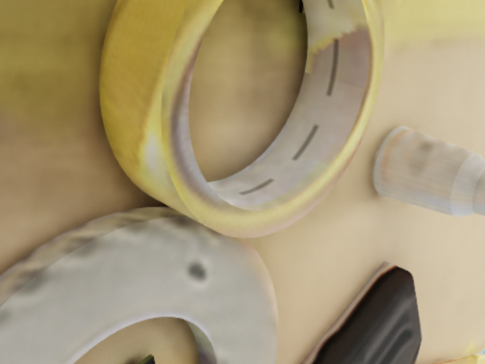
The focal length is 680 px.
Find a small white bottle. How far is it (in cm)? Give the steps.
Position in the image: (399, 169)
Opposite edges: (375, 155), (476, 187)
Apparent span = √((476 - 375)² + (187 - 155)²) = 106 px
True span ≈ 4.3 cm
Distance from the camera = focal length · true span / apparent span = 680 · 4.3 / 106 = 27.6 cm
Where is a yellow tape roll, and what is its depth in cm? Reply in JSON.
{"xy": [169, 45], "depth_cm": 15.3}
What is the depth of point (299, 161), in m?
0.219
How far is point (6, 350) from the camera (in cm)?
16.0
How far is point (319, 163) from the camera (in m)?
0.215
